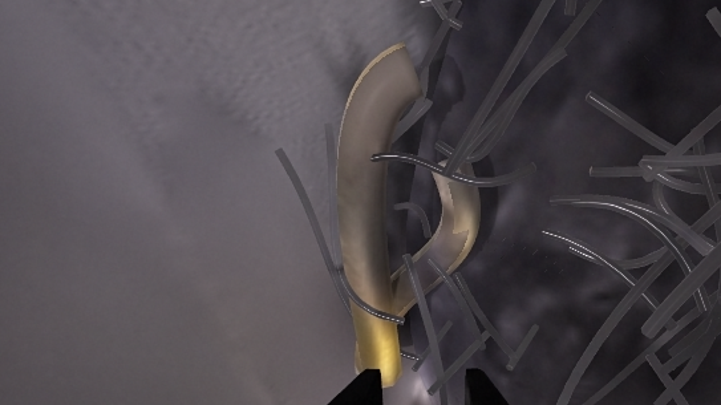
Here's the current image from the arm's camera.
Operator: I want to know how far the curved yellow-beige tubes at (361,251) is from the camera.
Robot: 118 mm
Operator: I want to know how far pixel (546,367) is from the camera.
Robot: 131 mm
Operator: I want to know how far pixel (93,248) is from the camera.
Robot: 97 mm
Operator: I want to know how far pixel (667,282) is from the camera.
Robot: 106 mm
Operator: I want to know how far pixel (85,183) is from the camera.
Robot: 92 mm
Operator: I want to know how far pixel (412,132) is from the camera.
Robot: 139 mm
